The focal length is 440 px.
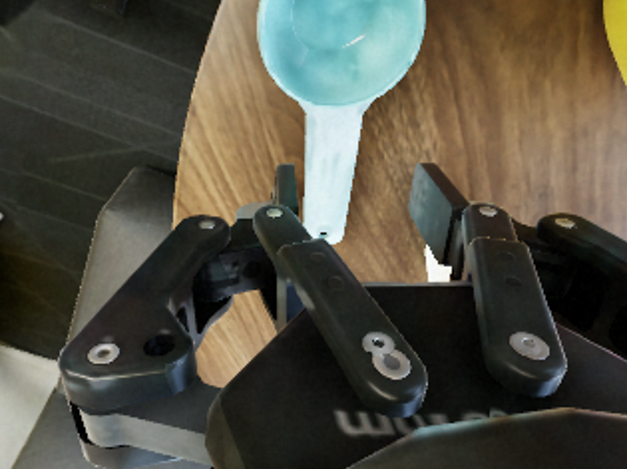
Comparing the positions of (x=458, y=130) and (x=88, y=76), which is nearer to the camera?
(x=458, y=130)

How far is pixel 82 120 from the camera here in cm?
120.6

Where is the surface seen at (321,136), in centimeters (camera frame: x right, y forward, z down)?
(0.3, 18.9, -4.2)

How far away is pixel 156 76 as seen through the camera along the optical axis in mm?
1165

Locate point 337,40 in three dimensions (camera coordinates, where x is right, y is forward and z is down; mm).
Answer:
(10, 192, -84)

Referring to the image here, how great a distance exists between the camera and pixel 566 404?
76mm

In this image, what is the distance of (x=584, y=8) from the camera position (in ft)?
0.645

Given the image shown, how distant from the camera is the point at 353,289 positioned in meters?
0.088

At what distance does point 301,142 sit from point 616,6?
12.8 cm

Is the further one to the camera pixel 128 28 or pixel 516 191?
pixel 128 28

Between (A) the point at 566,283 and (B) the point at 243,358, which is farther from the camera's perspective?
(B) the point at 243,358

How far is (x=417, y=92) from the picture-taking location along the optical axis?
20.9 cm

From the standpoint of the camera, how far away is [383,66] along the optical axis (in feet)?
0.612

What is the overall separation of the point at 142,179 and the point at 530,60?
1121mm

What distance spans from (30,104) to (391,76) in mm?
1324

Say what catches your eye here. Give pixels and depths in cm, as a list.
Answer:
- blue scoop [365,32]: 19.0 cm

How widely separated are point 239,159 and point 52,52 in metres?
1.194

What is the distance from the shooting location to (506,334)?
8.0 centimetres
